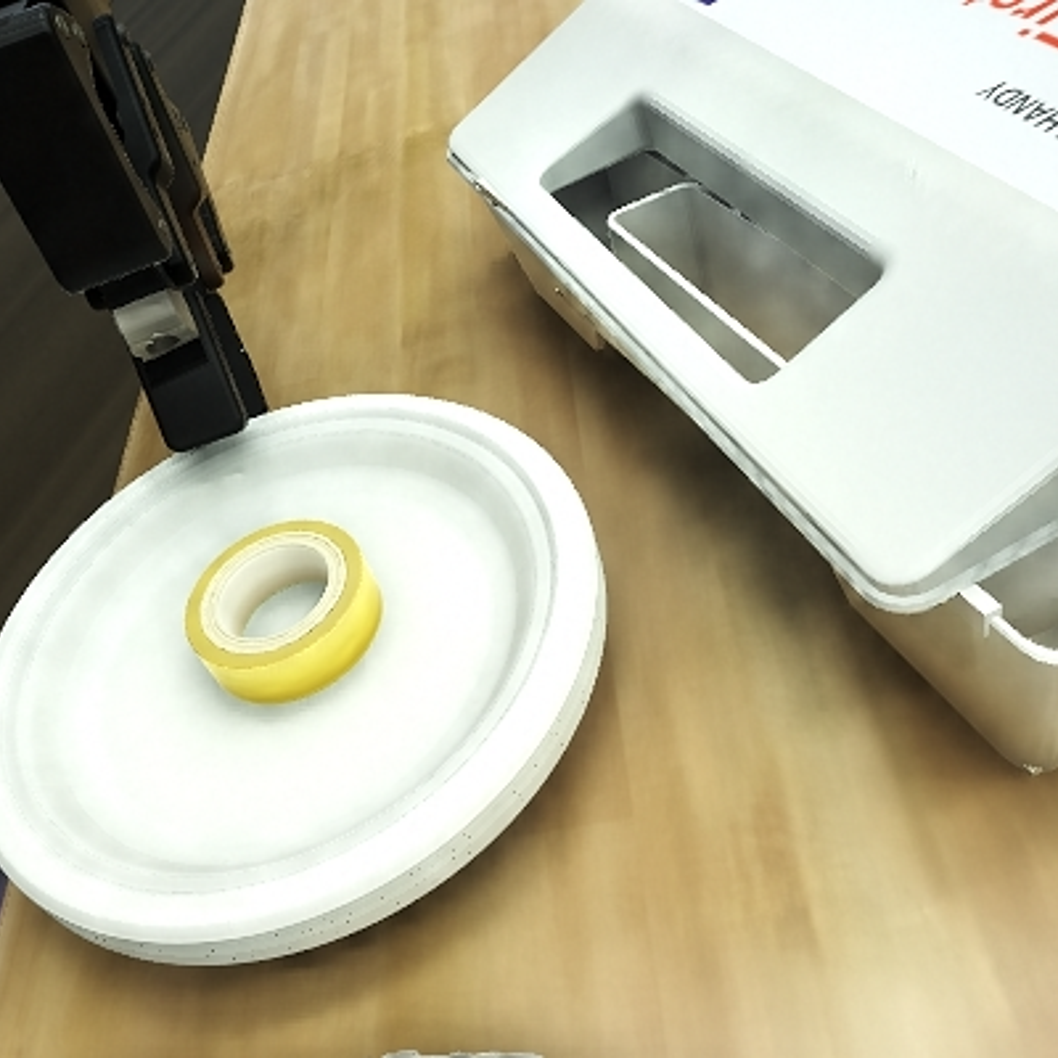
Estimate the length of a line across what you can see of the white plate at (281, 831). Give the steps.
Actual span: about 14.7 cm
Opposite edges: (2, 872), (576, 490)
Apparent span = sqrt((576 - 2)^2 + (872 - 490)^2) = 689 px
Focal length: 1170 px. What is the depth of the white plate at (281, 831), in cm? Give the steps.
Depth = focal length * actual span / apparent span = 1170 * 14.7 / 689 = 25.0 cm
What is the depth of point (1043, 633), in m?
0.231
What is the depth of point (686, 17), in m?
0.313
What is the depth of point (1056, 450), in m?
0.188
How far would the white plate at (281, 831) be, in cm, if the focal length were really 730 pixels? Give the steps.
Depth = focal length * actual span / apparent span = 730 * 14.7 / 689 = 15.6 cm
